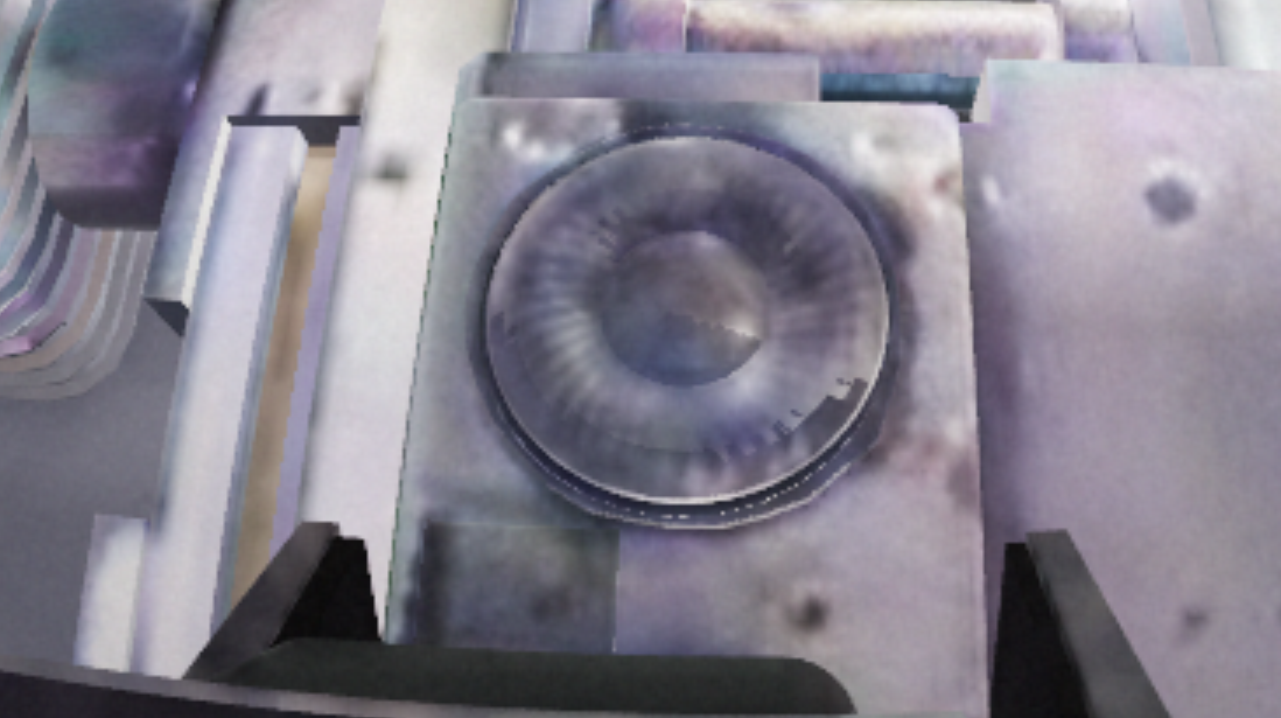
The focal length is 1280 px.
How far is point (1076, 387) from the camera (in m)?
0.150
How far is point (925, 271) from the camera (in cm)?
14.7
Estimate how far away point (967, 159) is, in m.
0.165
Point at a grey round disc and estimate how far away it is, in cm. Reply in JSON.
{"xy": [705, 295], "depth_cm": 14.0}
